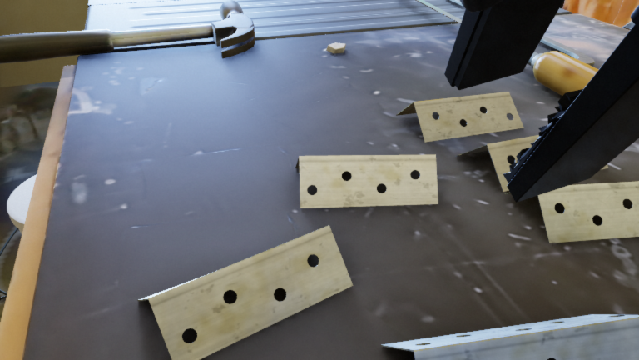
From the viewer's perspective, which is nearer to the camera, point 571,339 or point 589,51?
point 571,339

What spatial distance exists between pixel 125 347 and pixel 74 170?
15.2cm

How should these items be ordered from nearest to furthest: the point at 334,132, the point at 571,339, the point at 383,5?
the point at 571,339 < the point at 334,132 < the point at 383,5

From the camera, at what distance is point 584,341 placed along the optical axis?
0.176 metres

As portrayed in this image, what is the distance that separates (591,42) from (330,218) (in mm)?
454

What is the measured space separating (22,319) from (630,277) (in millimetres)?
283

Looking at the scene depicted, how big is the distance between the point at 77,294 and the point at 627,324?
224 mm

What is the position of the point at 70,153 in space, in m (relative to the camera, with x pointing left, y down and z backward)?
(0.164, -0.017, -0.320)

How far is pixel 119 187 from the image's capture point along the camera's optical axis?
288 mm

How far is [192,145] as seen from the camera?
333mm

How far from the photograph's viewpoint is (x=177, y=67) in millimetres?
459

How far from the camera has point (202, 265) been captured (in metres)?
0.233

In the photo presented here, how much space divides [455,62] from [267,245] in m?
0.128

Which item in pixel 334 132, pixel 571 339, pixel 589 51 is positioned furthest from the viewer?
pixel 589 51

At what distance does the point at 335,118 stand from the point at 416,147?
70 mm

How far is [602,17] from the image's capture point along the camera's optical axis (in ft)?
4.589

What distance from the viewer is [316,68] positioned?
0.464 metres

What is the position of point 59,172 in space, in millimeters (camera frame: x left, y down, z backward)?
(161, -5, -301)

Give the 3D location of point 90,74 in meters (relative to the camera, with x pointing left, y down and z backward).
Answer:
(0.208, -0.095, -0.441)

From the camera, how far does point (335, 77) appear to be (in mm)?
445

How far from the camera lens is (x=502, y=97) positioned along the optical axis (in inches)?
14.44

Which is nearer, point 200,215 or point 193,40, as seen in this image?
point 200,215

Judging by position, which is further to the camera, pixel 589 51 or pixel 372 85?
pixel 589 51
